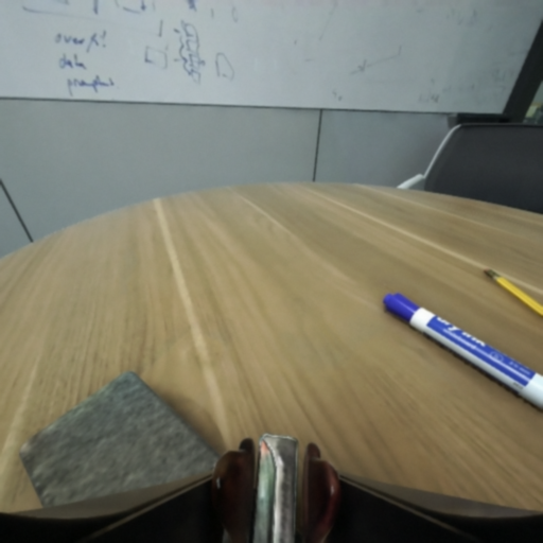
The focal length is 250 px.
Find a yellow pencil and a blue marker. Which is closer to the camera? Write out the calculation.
Yellow pencil: at (536, 305), depth ≈ 23.6 cm
Blue marker: at (509, 378), depth ≈ 16.3 cm
Depths: 16.3 < 23.6
Closer to the camera: blue marker
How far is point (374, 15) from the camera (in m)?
0.826
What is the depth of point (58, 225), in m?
0.818
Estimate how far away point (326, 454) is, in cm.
13.4
